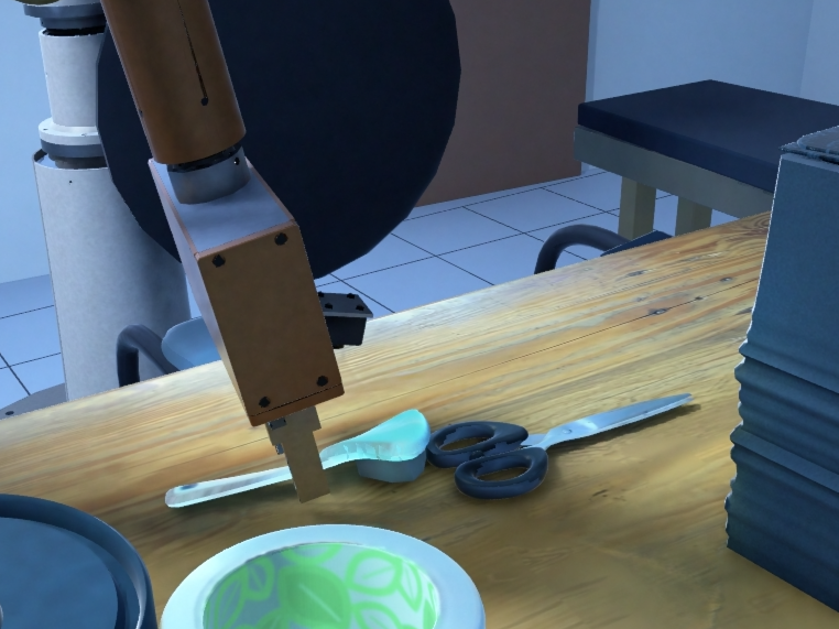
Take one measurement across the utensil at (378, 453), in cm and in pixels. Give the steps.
Actual span ≈ 3.1 cm
Endpoints: (368, 430), (392, 482)
Span in the image = sqrt((392 - 368)^2 + (482 - 430)^2) = 57 px
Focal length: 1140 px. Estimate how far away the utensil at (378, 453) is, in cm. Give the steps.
Depth = focal length * actual span / span in the image = 1140 * 3.1 / 57 = 62.0 cm
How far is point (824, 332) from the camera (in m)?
0.454
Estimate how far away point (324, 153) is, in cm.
125.3
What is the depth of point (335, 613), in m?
0.417
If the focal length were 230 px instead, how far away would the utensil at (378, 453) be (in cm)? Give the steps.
Depth = focal length * actual span / span in the image = 230 * 3.1 / 57 = 12.5 cm
